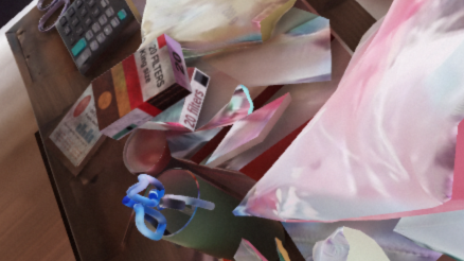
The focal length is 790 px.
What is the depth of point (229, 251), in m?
0.72
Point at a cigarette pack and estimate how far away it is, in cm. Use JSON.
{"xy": [130, 79], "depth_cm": 71.0}
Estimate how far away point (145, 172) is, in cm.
75.3
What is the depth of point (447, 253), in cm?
46.9
